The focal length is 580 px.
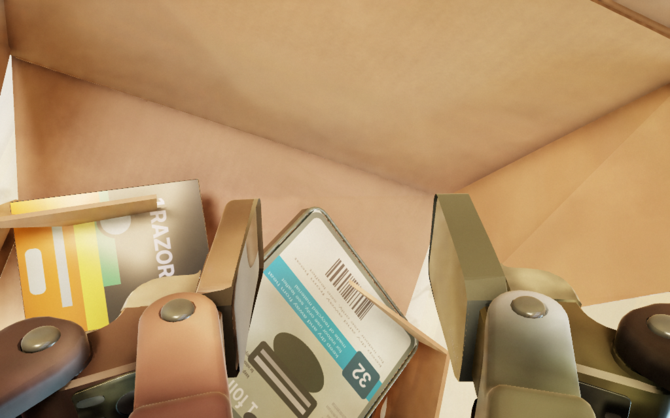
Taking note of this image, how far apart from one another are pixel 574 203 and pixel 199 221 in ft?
0.662

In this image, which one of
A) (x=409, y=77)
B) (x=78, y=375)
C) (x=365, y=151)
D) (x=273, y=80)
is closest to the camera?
(x=78, y=375)

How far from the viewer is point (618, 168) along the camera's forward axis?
26.3 centimetres

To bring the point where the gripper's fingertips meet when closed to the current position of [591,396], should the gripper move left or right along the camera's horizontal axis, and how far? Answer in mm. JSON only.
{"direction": "right", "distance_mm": 35}

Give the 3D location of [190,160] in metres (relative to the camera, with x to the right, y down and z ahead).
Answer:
(-0.093, -0.031, 0.371)

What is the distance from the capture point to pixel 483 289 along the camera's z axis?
96 mm

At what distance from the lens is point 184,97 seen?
33.9cm

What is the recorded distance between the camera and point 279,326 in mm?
293

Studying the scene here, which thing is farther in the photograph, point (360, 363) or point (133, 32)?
point (360, 363)

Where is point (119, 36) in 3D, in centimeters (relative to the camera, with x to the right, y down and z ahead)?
(-10.9, -8.7, 29.1)

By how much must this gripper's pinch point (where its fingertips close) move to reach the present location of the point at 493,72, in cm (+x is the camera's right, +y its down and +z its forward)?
(6.9, -6.6, 12.6)

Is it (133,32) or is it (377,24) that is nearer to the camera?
(377,24)

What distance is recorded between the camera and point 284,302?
0.972 feet

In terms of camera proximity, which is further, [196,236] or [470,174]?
[470,174]

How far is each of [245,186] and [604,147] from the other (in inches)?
8.57

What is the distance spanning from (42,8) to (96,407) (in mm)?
257

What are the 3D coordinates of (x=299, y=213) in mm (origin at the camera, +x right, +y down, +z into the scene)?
(-20, 2, 323)

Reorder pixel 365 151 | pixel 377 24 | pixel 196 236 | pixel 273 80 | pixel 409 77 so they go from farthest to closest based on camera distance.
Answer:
pixel 365 151 → pixel 196 236 → pixel 273 80 → pixel 409 77 → pixel 377 24

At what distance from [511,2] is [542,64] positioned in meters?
0.041

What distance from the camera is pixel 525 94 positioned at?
0.888ft

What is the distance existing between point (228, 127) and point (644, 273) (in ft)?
0.805

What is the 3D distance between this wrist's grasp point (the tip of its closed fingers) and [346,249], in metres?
0.185

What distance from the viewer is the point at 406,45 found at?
254mm

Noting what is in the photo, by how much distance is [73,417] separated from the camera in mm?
84

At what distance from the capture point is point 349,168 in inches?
15.21

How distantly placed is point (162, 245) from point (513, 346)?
0.276 m

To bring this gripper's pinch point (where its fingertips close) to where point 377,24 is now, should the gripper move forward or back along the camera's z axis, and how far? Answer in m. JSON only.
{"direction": "forward", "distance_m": 0.110}
